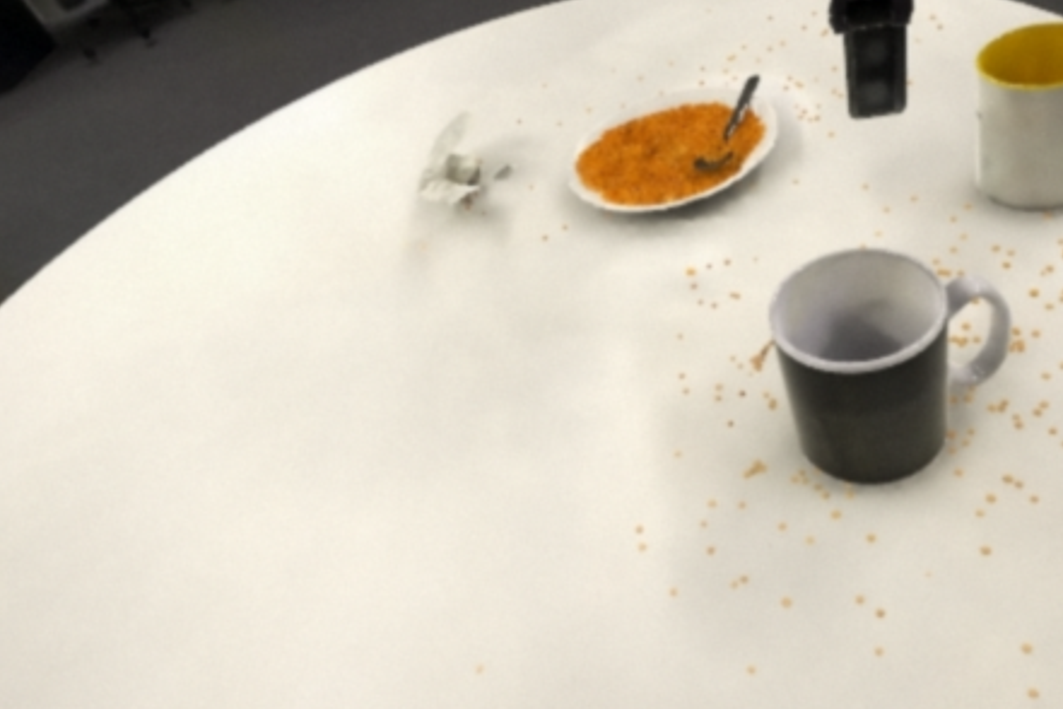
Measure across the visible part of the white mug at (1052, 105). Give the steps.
Real size ≈ 12.5 cm
Opposite edges: (1052, 22), (1052, 209)
Size in pixels = 209 - 22 = 187 px
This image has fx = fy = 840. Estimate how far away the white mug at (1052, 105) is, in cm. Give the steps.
Depth = focal length × real size / size in pixels = 840 × 12.5 / 187 = 56.1 cm
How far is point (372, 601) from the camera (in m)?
0.504
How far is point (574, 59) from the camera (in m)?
0.964
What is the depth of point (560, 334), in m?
0.630
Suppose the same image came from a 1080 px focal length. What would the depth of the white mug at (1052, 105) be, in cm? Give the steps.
Depth = focal length × real size / size in pixels = 1080 × 12.5 / 187 = 72.2 cm
